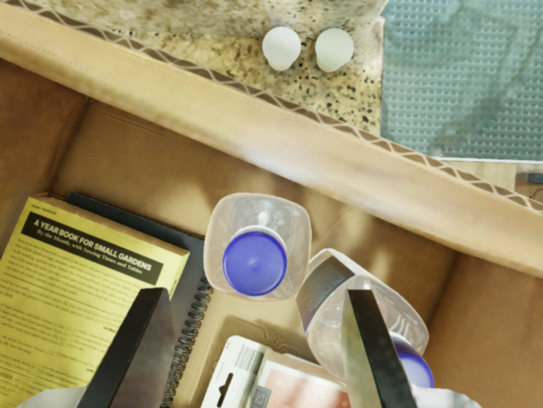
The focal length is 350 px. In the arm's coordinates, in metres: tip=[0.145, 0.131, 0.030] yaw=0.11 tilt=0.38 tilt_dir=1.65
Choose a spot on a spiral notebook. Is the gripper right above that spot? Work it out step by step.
Spiral notebook: pixel (194, 292)
Going straight down, the gripper lands at: (261, 269)
Offset right in the picture: about -0.064 m
Offset up in the picture: about -0.055 m
Picture right, in the arm's axes = (cos(yaw), sin(yaw)) = (cos(0.11), sin(0.11)) = (0.994, 0.110)
Picture up, in the arm's axes = (-sin(yaw), cos(yaw)) = (-0.110, 0.994)
Move = offset right * picture right + offset up * picture up = -0.064 * (0.994, 0.110) + (-0.055) * (-0.110, 0.994) = (-0.058, -0.062) m
Target = tip + move = (0.145, 0.131) + (-0.058, -0.062) = (0.087, 0.069) m
Length of the move = sqrt((-0.058)^2 + (-0.062)^2) = 0.085 m
Lined up (within 0.02 m)? 0.085 >= 0.02, so no
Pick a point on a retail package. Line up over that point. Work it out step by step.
Retail package: pixel (243, 350)
Going straight down, the gripper lands at: (261, 269)
Offset right in the picture: about -0.019 m
Offset up in the picture: about -0.105 m
Picture right, in the arm's axes = (cos(yaw), sin(yaw)) = (cos(0.11), sin(0.11)) = (0.994, 0.110)
Picture up, in the arm's axes = (-sin(yaw), cos(yaw)) = (-0.110, 0.994)
Move = offset right * picture right + offset up * picture up = -0.019 * (0.994, 0.110) + (-0.105) * (-0.110, 0.994) = (-0.007, -0.106) m
Target = tip + move = (0.145, 0.131) + (-0.007, -0.106) = (0.138, 0.025) m
Length of the move = sqrt((-0.007)^2 + (-0.106)^2) = 0.106 m
Lined up before moving (within 0.02 m)? 0.106 >= 0.02, so no
